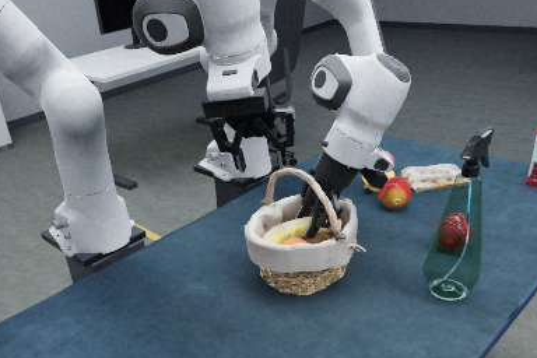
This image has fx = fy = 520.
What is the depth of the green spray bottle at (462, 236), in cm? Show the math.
True span: about 22.2 cm
Opposite edges: (441, 300), (482, 182)
Apparent span = sqrt((482 - 441)^2 + (300 - 182)^2) = 125 px
Depth = focal length * true span / apparent span = 520 * 22.2 / 125 = 92.4 cm
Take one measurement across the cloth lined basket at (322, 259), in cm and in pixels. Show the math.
True span: about 21.3 cm
Opposite edges: (257, 210), (346, 265)
Apparent span = sqrt((346 - 257)^2 + (265 - 210)^2) = 105 px
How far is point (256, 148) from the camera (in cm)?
142.4
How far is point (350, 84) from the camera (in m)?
0.88
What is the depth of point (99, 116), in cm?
98.8
